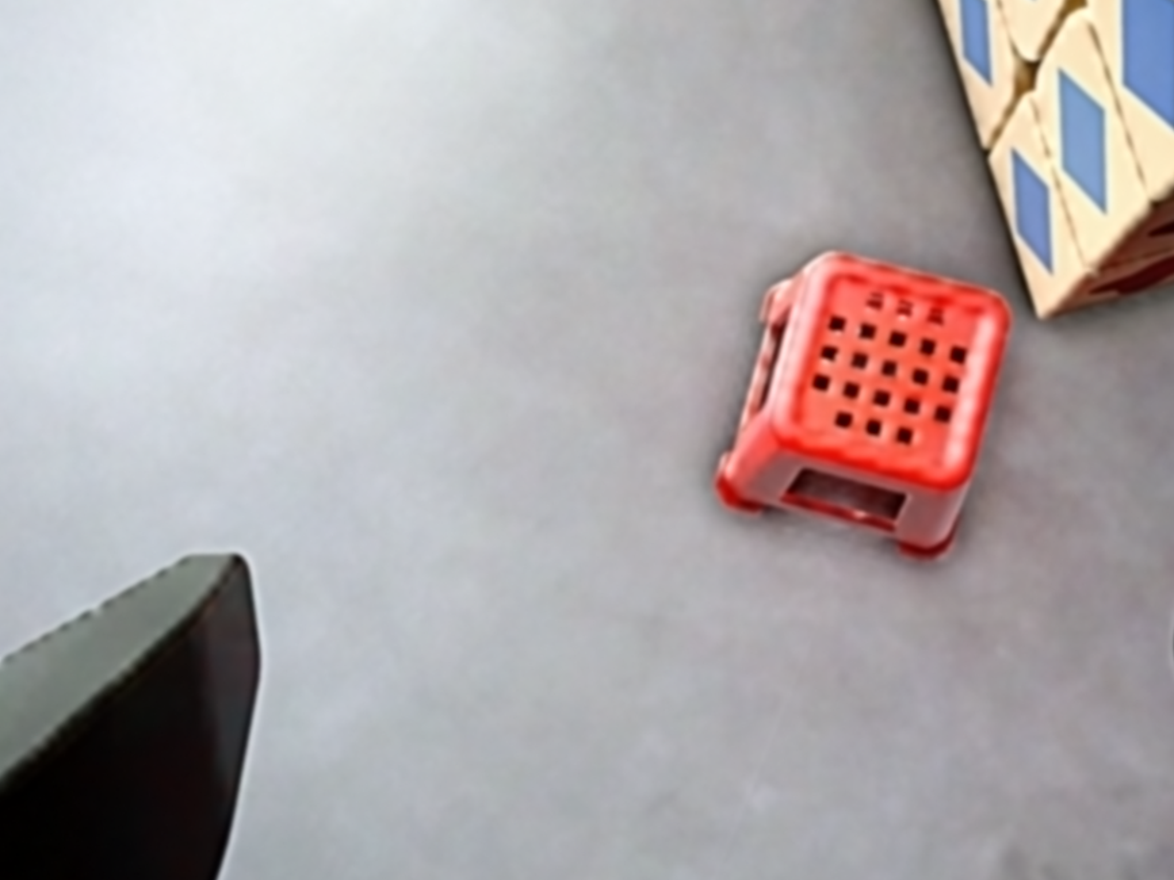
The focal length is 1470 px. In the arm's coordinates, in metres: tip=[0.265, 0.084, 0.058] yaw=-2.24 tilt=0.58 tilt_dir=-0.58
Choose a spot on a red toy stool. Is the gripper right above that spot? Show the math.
Red toy stool: at (926, 463)
Going straight down, the gripper lands at: (701, 650)
Gap right in the picture ≈ 0.030 m
Gap up in the picture ≈ 0.024 m
Picture right, in the arm's axes = (cos(yaw), sin(yaw)) = (cos(-2.24), sin(-2.24)) = (-0.620, -0.784)
Picture up, in the arm's axes = (-sin(yaw), cos(yaw)) = (0.784, -0.620)
Move = gap right · picture right + gap up · picture up = 0.030 · (-0.620, -0.784) + 0.024 · (0.784, -0.620) = (0.000, -0.038) m
New position = tip + move = (0.265, 0.084) + (0.000, -0.038) = (0.265, 0.046) m
Distance to move = √(0.000² + (-0.038)²) = 0.038 m
Lined up (within 0.02 m)? 0.038 ≥ 0.02, so no
